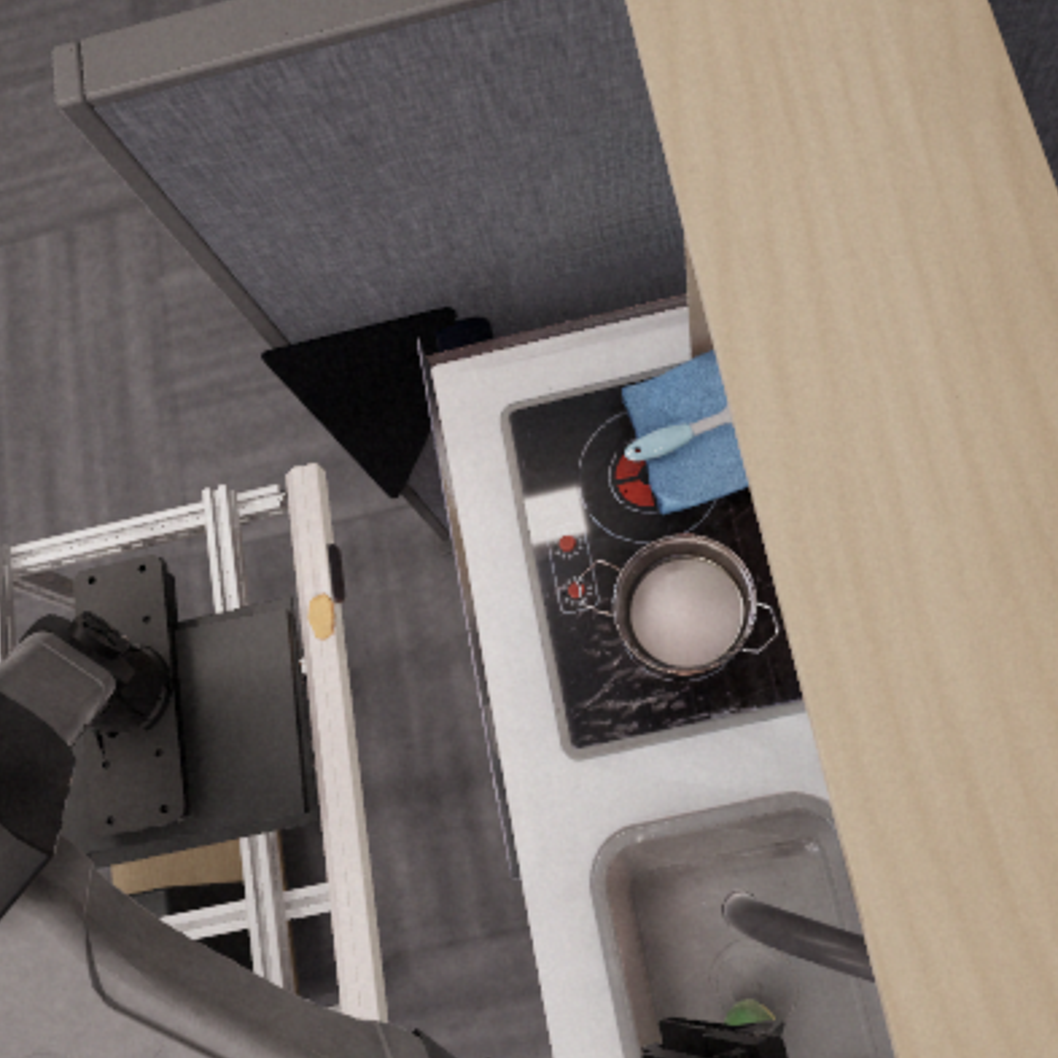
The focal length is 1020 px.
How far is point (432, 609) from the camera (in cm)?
143.3
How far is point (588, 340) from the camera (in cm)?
79.6
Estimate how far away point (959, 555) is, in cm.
29.0
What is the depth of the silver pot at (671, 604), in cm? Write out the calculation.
Real size ≈ 10.0 cm
Edges: (616, 628), (753, 580)
Apparent size = √((753 − 616)² + (628 − 580)²) = 145 px
Distance from the camera = focal length × real size ÷ apparent size = 1020 × 10.0 ÷ 145 = 70.3 cm
